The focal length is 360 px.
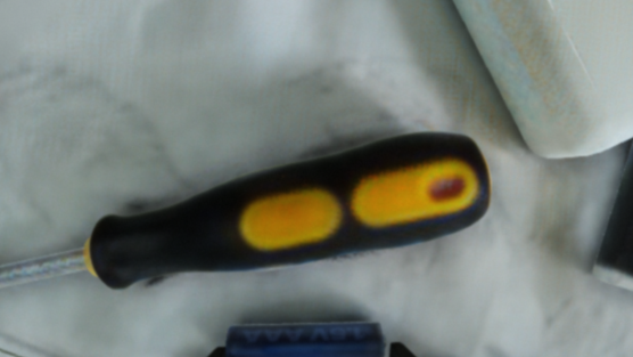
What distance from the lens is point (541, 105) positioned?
0.304 ft

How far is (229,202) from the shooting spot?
0.276 ft

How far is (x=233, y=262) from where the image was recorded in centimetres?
8.6

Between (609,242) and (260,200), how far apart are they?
0.099 m

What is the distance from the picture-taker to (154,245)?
0.284 ft

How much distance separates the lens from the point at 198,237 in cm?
8.4

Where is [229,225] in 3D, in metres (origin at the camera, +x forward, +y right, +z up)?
(0.083, -0.020, -0.011)

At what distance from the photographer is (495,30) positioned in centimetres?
9.5

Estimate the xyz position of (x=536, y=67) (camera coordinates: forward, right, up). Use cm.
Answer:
(9.0, 5.2, 2.6)

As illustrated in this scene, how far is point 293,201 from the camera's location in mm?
82

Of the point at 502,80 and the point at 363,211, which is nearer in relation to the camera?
the point at 363,211

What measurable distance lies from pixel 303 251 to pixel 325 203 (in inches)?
0.50

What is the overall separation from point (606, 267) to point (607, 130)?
41 mm

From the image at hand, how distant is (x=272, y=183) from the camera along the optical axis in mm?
85

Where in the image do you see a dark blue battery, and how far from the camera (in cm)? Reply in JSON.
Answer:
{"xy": [246, 337], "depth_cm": 9.7}

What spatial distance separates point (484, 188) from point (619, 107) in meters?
0.038
